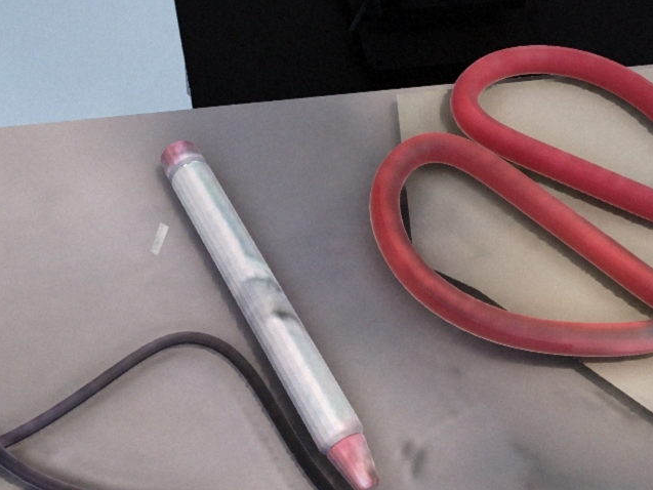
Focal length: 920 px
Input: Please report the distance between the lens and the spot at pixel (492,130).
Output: Approximately 26.8 cm.
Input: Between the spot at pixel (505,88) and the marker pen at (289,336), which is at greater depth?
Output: Looks like the spot at pixel (505,88).
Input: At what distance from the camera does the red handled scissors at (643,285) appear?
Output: It's 24.3 cm away.
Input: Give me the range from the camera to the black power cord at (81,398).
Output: About 22.3 cm.
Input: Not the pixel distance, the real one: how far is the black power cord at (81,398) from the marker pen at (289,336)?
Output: Approximately 5.3 cm.
